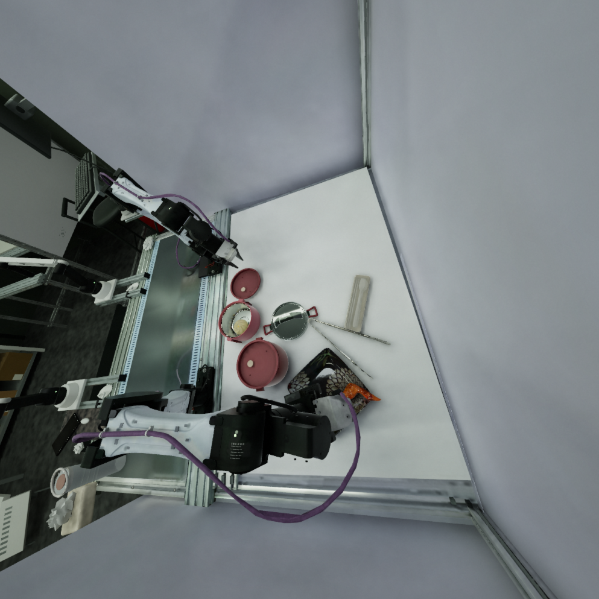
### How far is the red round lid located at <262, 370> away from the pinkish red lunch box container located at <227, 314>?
29.5 cm

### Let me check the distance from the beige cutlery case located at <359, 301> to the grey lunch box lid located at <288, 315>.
25.1 cm

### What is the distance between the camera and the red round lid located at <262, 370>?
62.7 cm

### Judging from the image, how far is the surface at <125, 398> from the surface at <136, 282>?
103.0 cm

